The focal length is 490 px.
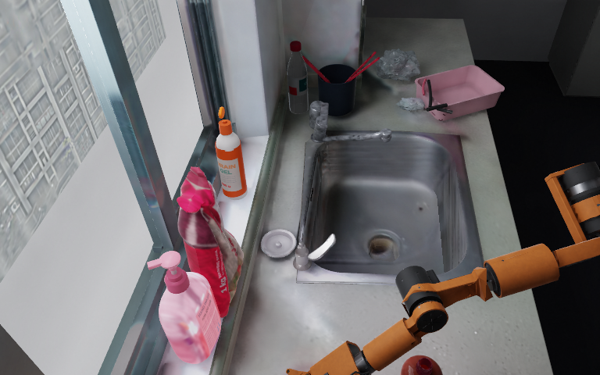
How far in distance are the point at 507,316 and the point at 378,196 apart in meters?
0.573

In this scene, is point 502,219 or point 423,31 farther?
point 423,31

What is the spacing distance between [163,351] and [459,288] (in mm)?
557

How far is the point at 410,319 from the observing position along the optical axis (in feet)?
2.419

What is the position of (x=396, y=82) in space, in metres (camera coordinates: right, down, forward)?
(0.329, -0.358, 1.672)

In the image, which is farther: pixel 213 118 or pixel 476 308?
pixel 213 118

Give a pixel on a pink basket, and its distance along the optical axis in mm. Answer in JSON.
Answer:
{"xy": [463, 95], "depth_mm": 1593}

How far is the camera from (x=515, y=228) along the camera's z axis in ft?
3.891

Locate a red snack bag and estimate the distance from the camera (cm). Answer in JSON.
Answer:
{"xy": [222, 250], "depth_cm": 94.9}

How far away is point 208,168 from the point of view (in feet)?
4.032

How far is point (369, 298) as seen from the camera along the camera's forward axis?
1.060 m

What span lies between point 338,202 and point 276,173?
9.31 inches

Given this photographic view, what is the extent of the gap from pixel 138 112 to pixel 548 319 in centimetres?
177.0

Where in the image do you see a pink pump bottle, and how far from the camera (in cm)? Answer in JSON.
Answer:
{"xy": [197, 319], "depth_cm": 83.3}

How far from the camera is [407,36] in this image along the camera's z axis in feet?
6.250

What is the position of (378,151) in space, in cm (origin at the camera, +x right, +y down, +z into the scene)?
(23.8, -11.0, 149.0)

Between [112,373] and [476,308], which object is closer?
[112,373]

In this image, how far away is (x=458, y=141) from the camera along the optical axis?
4.686 ft

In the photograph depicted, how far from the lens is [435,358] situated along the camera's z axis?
0.957 meters

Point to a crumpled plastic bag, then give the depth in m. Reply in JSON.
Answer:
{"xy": [404, 68], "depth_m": 1.600}

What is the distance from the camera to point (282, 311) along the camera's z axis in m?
1.046

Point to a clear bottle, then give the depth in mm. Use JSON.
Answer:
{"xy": [300, 87], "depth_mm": 1488}
